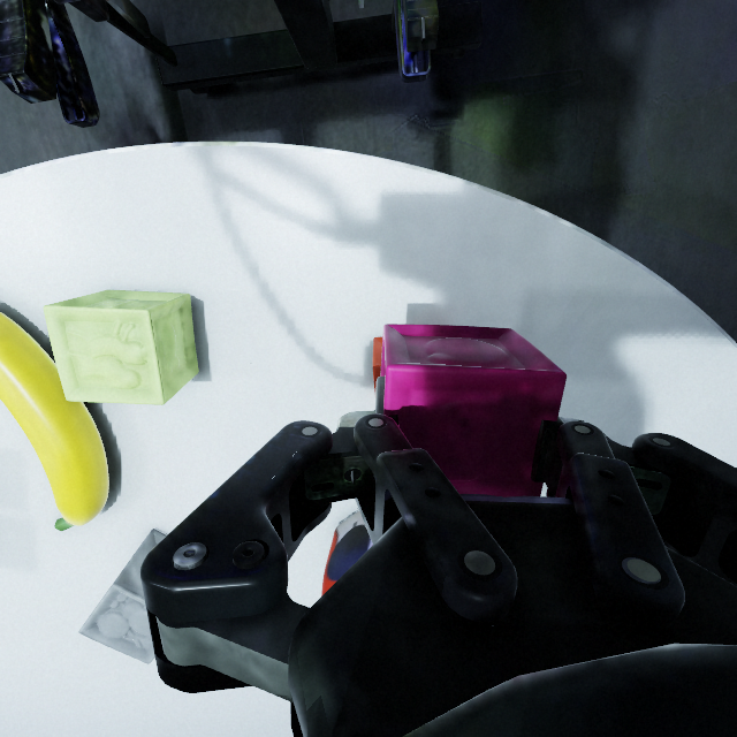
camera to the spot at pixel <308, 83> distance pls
Approximately 85.3 centimeters.
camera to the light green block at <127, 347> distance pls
Approximately 21.6 centimeters.
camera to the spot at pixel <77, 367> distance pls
Approximately 22.3 centimeters.
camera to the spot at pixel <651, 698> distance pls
Approximately 3.0 centimeters.
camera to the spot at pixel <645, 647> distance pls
Approximately 6.0 centimeters.
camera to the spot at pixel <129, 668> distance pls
Approximately 37.6 centimeters.
